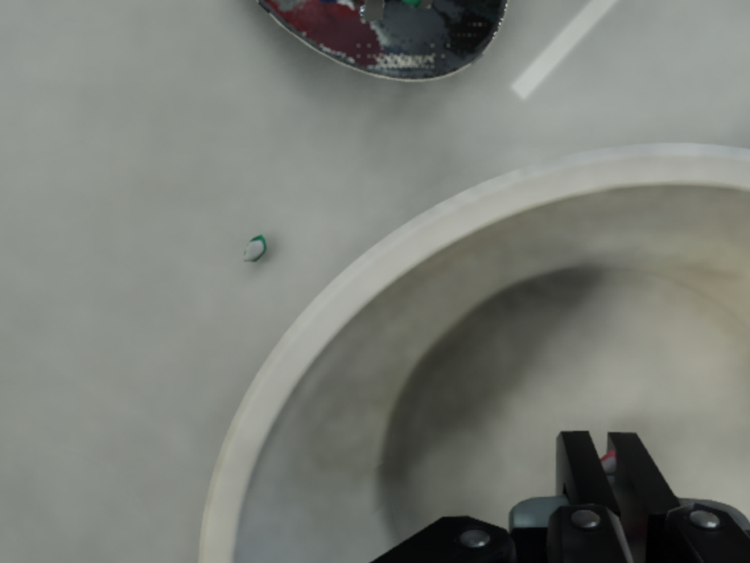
distance from camera to the spot at pixel [181, 337]? Answer: 17.7 cm
Relative to the gripper, is the spot at pixel [181, 337] on the left? (Y/N) Answer: Y
